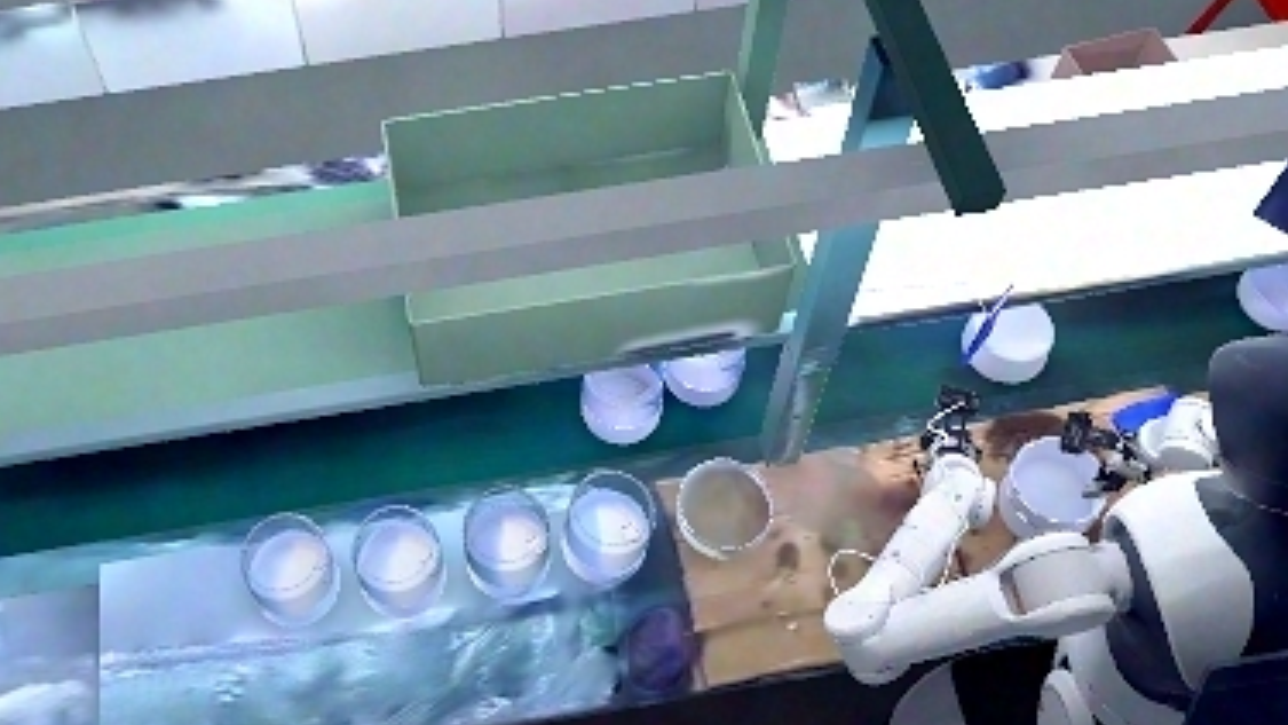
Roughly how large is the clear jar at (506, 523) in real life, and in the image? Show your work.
Actual span: about 19.2 cm
Opposite edges: (506, 484), (506, 597)
Apparent span = 597 - 484 = 113 px
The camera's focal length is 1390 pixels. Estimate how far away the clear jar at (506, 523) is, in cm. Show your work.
Depth = focal length * actual span / apparent span = 1390 * 19.2 / 113 = 236.2 cm
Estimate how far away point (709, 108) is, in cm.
243.2
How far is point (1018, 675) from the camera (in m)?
2.867
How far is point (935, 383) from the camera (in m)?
2.708
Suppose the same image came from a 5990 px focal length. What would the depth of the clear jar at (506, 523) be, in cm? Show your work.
Depth = focal length * actual span / apparent span = 5990 * 19.2 / 113 = 1017.8 cm
